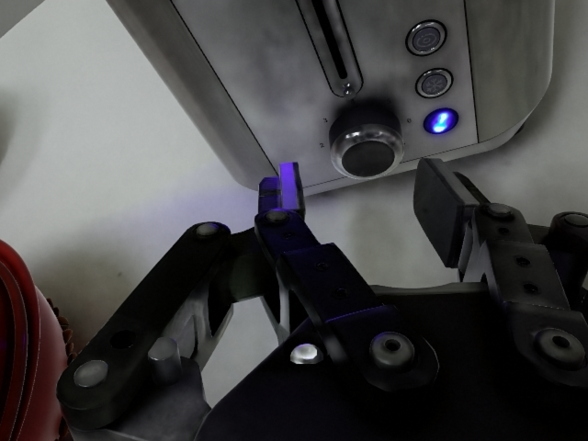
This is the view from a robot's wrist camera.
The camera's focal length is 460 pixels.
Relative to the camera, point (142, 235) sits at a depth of 26.2 cm.
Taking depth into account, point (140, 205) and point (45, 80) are 20.6 cm apart.
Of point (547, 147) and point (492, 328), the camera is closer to point (492, 328).
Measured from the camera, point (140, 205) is 27.5 cm away.
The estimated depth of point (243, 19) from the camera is 14.1 cm.
